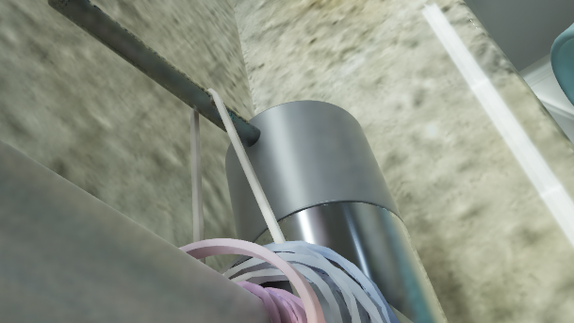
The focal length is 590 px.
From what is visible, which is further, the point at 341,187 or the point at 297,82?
the point at 297,82

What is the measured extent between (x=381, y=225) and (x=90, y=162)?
3.55 inches

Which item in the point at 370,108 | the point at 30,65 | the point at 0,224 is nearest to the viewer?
the point at 0,224

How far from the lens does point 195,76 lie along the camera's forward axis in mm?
289

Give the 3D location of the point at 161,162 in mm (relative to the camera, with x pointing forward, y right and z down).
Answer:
(216, -46, 0)

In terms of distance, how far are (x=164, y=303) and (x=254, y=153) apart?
3.92 inches

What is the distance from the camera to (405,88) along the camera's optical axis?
275 millimetres

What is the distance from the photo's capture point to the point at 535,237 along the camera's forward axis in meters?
0.203

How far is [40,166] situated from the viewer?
0.072m

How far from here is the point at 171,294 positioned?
0.262ft

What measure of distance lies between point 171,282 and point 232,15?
0.345 metres

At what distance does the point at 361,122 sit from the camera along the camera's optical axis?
0.280 metres

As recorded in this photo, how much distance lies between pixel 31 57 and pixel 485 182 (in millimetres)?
165

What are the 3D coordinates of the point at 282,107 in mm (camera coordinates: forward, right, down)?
(183, -1, -17)

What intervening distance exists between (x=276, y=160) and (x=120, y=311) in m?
0.098

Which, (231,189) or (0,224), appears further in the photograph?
(231,189)

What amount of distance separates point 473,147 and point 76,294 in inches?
7.67

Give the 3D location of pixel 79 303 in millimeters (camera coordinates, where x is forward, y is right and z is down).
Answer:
(70, -25, 17)

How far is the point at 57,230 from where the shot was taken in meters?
0.068

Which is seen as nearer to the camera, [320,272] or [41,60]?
[320,272]

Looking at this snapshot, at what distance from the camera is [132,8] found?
0.878 feet

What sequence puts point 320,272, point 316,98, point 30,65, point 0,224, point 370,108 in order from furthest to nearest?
point 316,98 > point 370,108 > point 30,65 > point 320,272 > point 0,224

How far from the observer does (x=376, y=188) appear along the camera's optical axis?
164 mm
